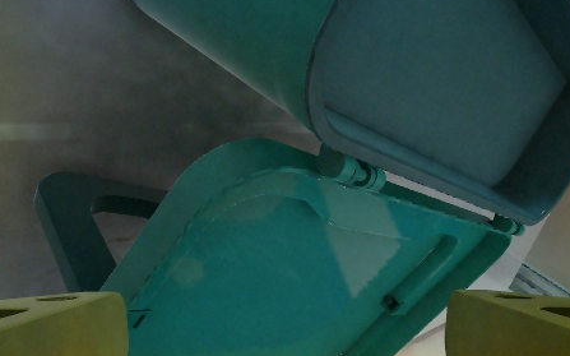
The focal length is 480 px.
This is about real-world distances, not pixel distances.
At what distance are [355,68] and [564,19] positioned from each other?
9.1cm

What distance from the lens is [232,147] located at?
12.1 centimetres

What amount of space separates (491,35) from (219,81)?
0.13 m

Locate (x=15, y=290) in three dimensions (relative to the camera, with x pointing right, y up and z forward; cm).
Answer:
(-12.6, -5.3, 22.7)

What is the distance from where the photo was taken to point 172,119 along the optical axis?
233mm

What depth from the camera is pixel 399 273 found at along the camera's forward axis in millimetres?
273

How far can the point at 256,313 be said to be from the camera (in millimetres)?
218

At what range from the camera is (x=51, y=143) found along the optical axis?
8.02 inches

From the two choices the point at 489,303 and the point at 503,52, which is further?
the point at 503,52

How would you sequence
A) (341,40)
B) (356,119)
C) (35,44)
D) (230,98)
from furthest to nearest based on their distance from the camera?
(230,98) → (35,44) → (356,119) → (341,40)

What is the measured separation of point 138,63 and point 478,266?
21.2 centimetres

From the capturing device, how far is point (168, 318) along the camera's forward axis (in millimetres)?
183

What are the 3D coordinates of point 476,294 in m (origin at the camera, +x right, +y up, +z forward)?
(0.031, -0.019, 0.078)

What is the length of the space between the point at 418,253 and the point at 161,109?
0.16 meters

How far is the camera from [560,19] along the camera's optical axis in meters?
0.18

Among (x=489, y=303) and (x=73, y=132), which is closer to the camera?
(x=489, y=303)

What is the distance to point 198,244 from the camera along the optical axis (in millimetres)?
160

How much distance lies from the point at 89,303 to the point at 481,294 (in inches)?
2.45

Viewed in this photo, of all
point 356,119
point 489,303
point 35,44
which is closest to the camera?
point 489,303

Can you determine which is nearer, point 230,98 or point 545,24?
point 545,24

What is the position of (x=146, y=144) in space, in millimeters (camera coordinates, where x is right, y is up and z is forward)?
(-67, 16, 231)

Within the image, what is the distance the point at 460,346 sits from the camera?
81mm

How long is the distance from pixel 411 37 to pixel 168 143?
13.2 cm
